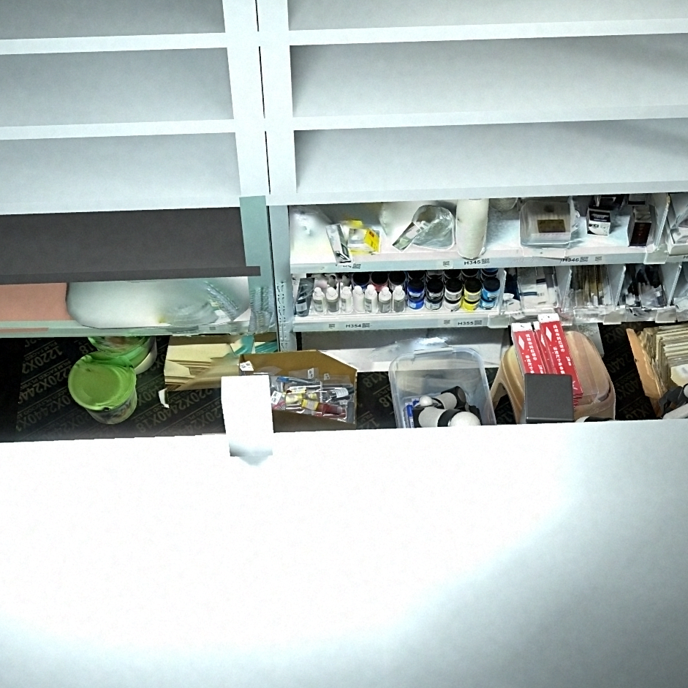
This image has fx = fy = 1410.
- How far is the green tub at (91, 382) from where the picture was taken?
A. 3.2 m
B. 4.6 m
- B
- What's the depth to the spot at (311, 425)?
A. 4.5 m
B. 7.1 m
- A
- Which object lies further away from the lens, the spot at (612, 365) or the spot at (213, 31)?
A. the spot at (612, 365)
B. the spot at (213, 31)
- A
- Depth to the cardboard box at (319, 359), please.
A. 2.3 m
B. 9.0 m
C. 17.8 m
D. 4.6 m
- D
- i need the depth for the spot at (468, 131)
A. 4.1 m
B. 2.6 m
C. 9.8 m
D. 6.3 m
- A
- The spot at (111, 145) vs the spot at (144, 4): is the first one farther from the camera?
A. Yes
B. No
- A
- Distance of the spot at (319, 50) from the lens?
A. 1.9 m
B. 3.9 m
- B
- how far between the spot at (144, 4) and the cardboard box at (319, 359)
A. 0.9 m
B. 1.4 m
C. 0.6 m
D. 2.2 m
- B
